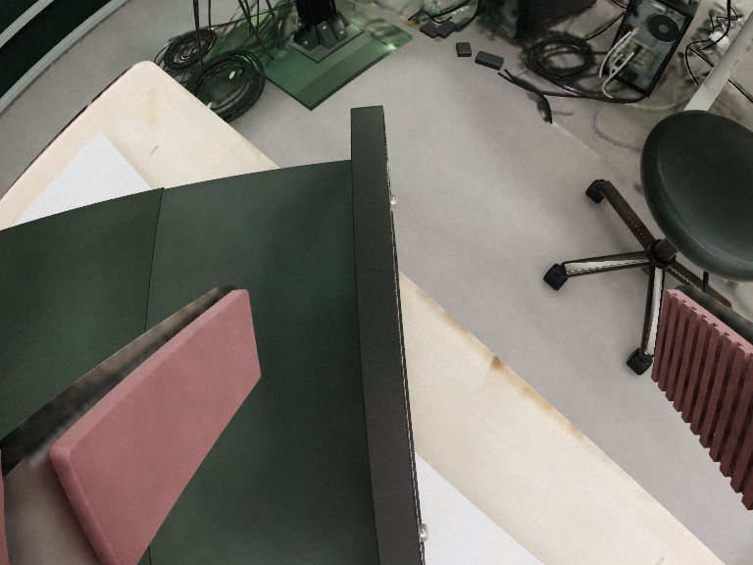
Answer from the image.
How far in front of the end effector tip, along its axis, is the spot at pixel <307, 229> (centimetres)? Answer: 12.5 centimetres
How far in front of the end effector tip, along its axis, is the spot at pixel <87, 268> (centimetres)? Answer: 11.1 centimetres
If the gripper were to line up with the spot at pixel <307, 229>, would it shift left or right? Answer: left
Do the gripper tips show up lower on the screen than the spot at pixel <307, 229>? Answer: yes
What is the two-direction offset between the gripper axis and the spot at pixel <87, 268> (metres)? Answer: left 0.194 metres / down 0.010 metres
